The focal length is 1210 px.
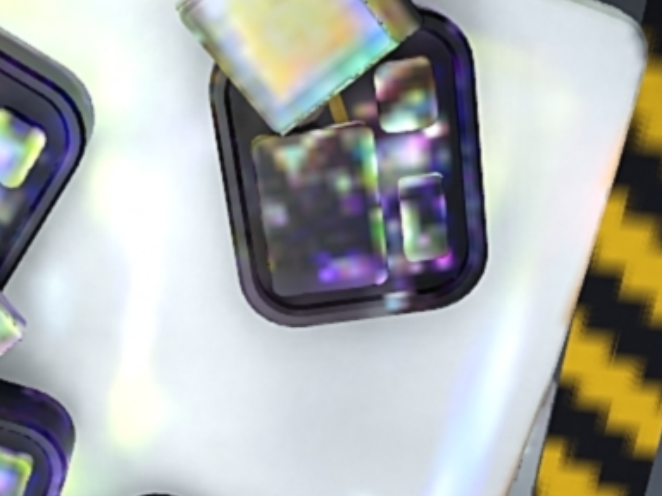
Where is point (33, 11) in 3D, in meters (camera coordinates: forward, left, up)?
(0.188, 0.046, 0.037)

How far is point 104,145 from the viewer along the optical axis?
0.645 feet

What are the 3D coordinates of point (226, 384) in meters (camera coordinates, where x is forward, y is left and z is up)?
(0.214, 0.019, -0.024)

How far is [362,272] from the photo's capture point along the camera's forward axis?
0.640 ft

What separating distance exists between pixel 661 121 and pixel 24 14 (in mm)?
858

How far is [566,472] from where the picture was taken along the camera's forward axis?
1.10 metres

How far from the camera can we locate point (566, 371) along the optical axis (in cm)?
106.4

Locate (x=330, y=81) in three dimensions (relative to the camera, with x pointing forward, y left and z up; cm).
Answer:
(18.0, 0.0, 2.4)

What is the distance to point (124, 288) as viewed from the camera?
0.676 ft

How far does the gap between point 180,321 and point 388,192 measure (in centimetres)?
4.4

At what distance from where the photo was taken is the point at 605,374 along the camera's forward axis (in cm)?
106.7

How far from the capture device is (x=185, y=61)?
193 mm

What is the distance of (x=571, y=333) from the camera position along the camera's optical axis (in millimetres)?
1051

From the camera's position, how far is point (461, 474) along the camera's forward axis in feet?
0.73

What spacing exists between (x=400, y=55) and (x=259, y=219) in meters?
0.03
